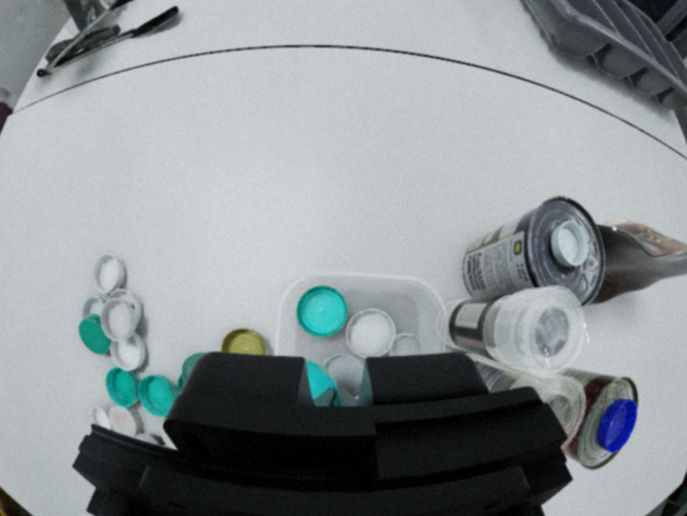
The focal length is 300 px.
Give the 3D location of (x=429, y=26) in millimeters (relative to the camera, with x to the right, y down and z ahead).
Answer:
(119, -315, 312)

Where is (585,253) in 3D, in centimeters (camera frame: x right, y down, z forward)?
(15.1, -0.2, 14.4)

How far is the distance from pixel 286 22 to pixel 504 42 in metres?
0.315

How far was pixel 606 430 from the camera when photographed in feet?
0.408

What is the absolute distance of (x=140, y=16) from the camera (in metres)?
0.310

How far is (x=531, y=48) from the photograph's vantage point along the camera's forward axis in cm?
31.9

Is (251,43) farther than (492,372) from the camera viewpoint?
Yes

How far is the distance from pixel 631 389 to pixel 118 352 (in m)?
0.461

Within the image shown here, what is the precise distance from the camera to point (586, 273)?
15.5 centimetres

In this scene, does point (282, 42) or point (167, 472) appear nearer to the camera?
point (167, 472)

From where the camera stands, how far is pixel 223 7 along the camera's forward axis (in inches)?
12.17

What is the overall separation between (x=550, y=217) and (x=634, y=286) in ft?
0.508

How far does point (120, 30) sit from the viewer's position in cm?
30.2

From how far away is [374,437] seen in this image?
0.034 meters

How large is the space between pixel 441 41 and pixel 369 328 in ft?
1.196

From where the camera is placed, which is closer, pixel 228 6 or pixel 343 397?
pixel 343 397

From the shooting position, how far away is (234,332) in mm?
234

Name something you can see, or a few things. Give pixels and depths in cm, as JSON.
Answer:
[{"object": "white cap", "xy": [363, 331], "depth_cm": 24.3}, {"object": "blue cap", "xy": [619, 430], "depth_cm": 13.3}]
